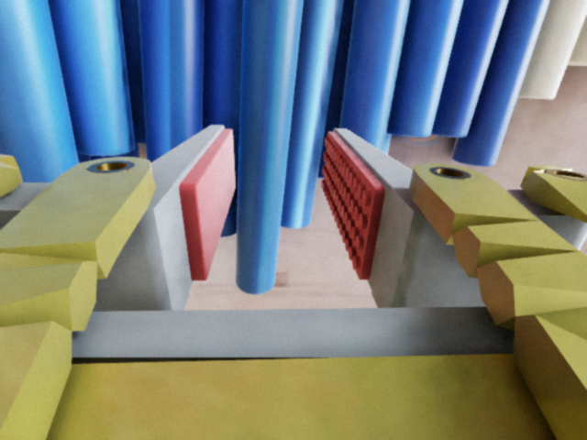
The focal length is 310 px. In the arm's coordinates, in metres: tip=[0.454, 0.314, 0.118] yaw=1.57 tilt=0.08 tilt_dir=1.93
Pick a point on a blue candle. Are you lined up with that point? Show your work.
Blue candle: pixel (267, 109)
Spot straight below the gripper: (273, 145)
Offset right in the image ≈ -0.003 m
Offset up in the image ≈ 0.014 m
Image right, in the arm's axes = (cos(yaw), sin(yaw)) = (cos(1.57), sin(1.57)) = (0.001, 1.000)
Image up, in the arm's axes = (-sin(yaw), cos(yaw)) = (-1.000, 0.001)
Move = offset right * image right + offset up * image up = -0.003 * (0.001, 1.000) + 0.014 * (-1.000, 0.001) = (-0.014, -0.003) m
New position = tip + move = (0.454, 0.314) + (-0.014, -0.003) = (0.440, 0.311) m
Length of the move = sqrt((-0.014)^2 + (-0.003)^2) = 0.014 m
Lined up (within 0.02 m)? 0.014 < 0.02, so yes
